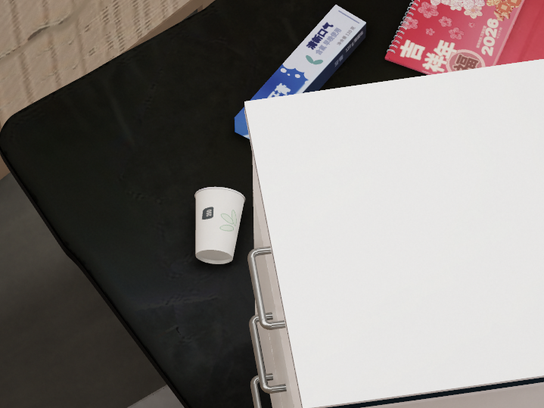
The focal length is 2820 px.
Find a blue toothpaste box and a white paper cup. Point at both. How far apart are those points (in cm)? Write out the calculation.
Blue toothpaste box: pixel (317, 70), depth ≈ 383.5 cm
White paper cup: pixel (215, 201), depth ≈ 371.1 cm
Difference across the image ≈ 22.7 cm
Depth difference = 383.5 - 371.1 = 12.4 cm
Total distance = √(difference across the image² + depth difference²) = √(22.7² + 12.4²) = 25.9 cm
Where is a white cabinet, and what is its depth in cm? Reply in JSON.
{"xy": [522, 391], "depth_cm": 307.4}
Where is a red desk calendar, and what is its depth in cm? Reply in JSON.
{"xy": [488, 31], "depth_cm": 390.1}
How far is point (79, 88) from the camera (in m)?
3.863
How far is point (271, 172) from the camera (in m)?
3.153
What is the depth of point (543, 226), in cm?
312.2
